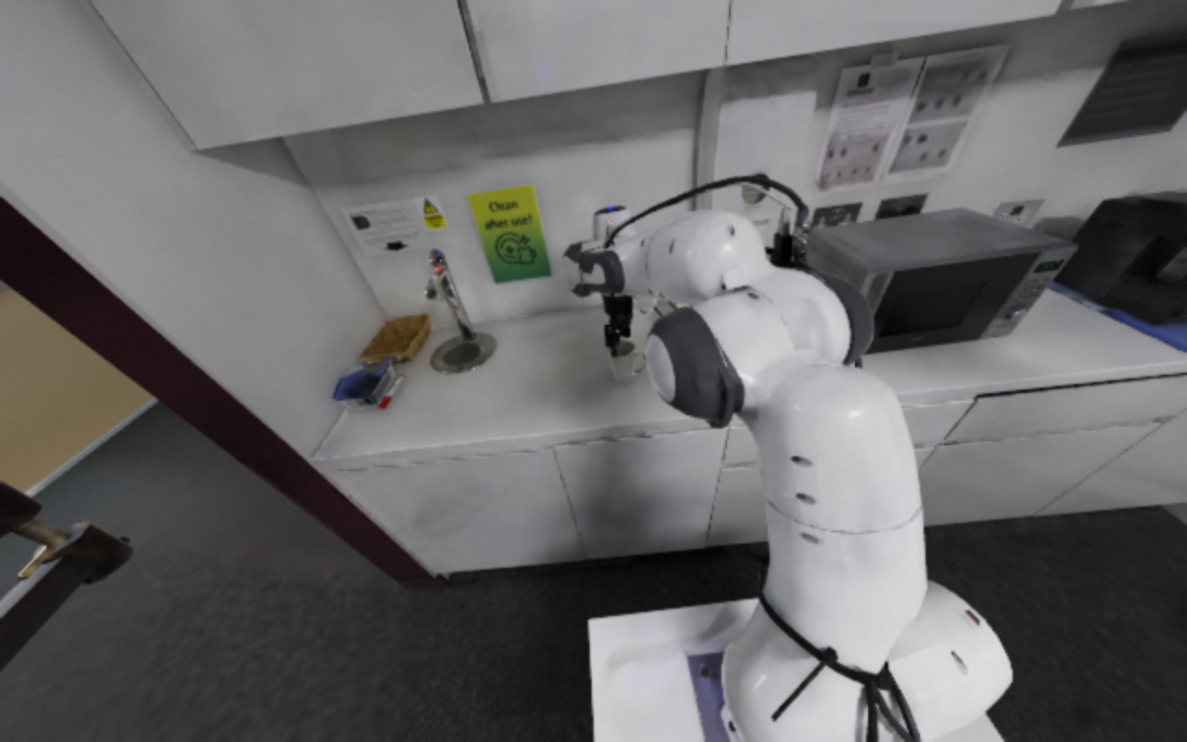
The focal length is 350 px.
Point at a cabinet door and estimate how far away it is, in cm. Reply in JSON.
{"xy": [663, 496], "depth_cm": 108.6}
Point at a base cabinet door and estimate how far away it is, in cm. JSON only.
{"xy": [1132, 475], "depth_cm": 113.0}
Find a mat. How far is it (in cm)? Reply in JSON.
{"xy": [1165, 332], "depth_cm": 86.5}
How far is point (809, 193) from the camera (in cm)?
107.4
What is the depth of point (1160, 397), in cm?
88.4
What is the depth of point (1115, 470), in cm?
110.3
